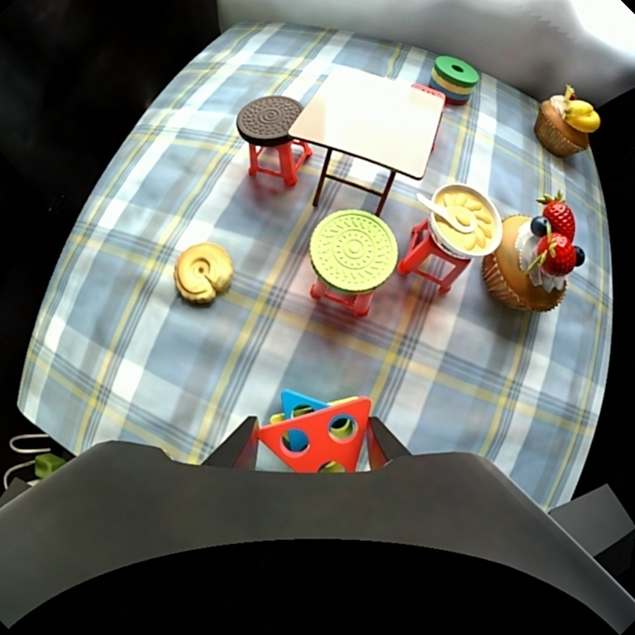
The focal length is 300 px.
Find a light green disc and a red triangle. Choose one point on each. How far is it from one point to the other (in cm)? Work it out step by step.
Light green disc: pixel (360, 250), depth ~ 14.5 cm
Red triangle: pixel (337, 450), depth ~ 12.3 cm
Offset across the image ~ 9.1 cm
Depth offset = 14.5 - 12.3 = 2.2 cm
Straight-line distance = sqrt(offset across the image**2 + depth offset**2) = sqrt(9.1**2 + 2.2**2) = 9.4 cm
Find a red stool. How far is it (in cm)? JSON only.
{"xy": [459, 269], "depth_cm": 15.9}
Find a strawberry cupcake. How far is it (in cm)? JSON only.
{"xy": [545, 248], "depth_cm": 12.7}
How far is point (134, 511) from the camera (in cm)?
1.4
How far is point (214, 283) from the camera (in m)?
0.182
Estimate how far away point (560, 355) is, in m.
0.183
